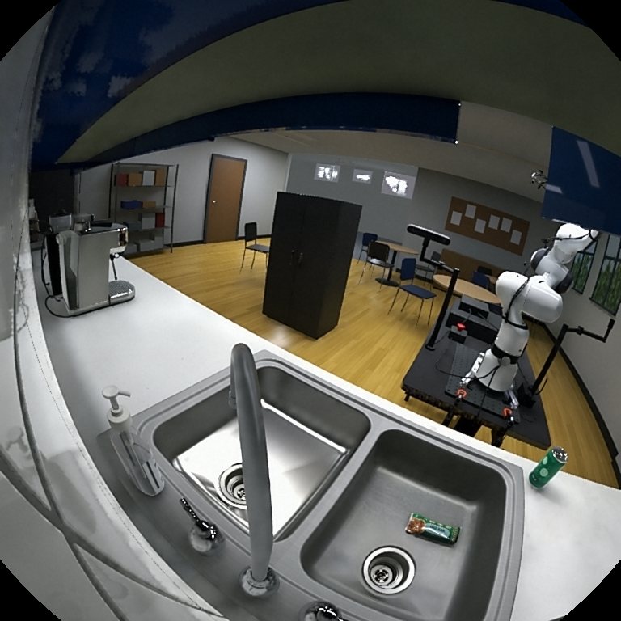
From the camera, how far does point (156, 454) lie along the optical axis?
420mm

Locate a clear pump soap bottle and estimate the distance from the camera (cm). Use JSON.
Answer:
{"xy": [137, 448], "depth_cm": 29.4}

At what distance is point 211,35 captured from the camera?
158 millimetres

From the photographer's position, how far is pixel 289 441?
2.203 feet

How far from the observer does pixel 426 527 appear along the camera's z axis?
0.435 metres

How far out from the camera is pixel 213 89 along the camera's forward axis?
30.8 centimetres

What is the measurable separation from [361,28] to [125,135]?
0.800 meters

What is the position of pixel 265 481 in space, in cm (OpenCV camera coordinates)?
(-2.8, 10.7, 14.7)

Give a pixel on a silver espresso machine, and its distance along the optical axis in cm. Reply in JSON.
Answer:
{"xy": [81, 282], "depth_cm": 74.0}

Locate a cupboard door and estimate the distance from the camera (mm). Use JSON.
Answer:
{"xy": [183, 137], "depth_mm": 493}

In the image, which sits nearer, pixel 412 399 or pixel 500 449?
pixel 500 449

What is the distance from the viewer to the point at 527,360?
1128 millimetres

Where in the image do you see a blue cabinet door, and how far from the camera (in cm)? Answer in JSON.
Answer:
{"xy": [388, 116], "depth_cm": 27.6}

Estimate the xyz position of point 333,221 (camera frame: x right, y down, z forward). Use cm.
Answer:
(19.5, -74.9, 223.3)

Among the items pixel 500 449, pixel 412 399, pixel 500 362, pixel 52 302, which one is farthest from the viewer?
pixel 412 399

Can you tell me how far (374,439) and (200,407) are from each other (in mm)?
413

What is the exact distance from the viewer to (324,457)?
2.089 ft

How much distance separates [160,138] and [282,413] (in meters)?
0.841

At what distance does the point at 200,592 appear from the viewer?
0.693 feet

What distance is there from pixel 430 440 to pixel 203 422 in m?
0.562

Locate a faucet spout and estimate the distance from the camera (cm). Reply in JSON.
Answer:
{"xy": [261, 536], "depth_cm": 14.0}

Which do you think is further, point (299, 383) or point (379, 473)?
point (299, 383)

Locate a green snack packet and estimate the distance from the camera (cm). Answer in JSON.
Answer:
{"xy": [434, 528], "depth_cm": 43.0}
